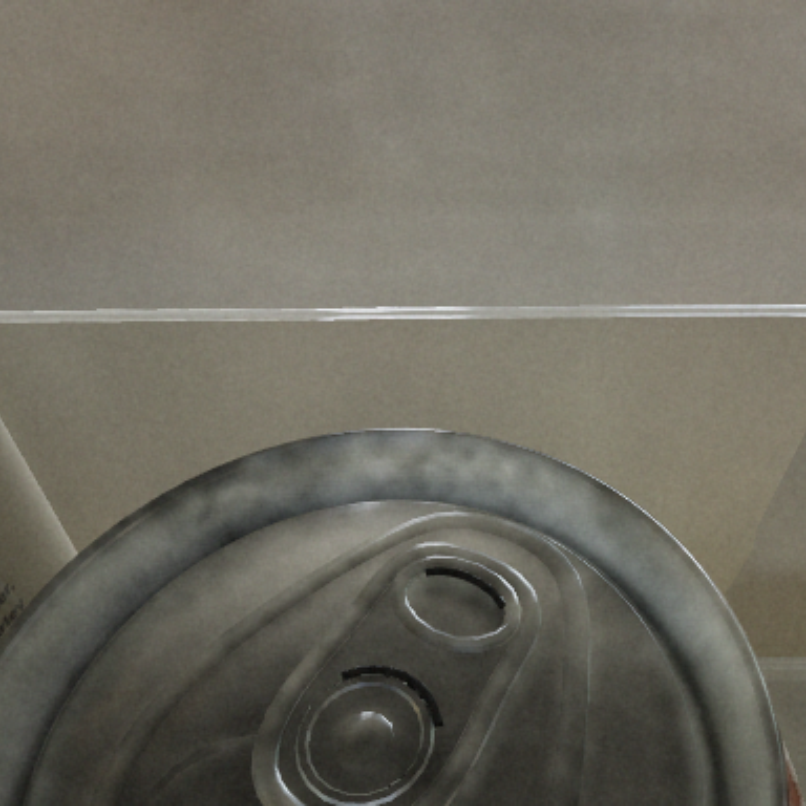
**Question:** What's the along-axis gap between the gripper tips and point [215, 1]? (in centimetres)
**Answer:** Approximately 6.1 centimetres.

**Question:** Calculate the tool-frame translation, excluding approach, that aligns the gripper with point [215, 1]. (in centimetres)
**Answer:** It's 3.3 centimetres to the left and 5.7 centimetres up.

